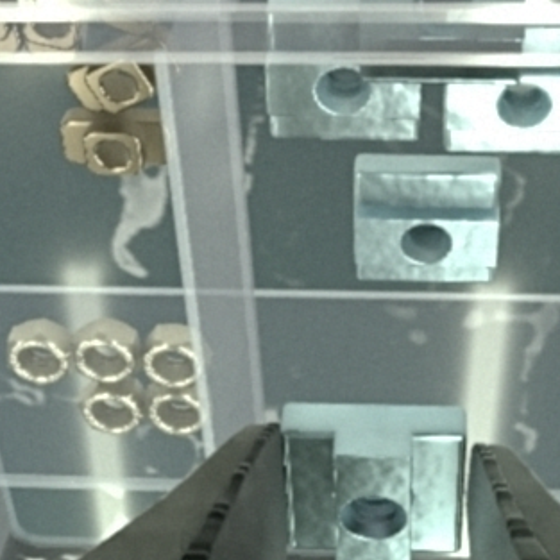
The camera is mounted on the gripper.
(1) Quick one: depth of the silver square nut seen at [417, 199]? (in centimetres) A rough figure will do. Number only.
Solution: 18
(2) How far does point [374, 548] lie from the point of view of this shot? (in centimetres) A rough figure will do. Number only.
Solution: 15
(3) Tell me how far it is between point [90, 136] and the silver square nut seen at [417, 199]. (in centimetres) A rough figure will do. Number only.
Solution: 4
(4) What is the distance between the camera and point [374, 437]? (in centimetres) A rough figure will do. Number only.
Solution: 14
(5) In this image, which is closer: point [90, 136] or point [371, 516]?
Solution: point [371, 516]
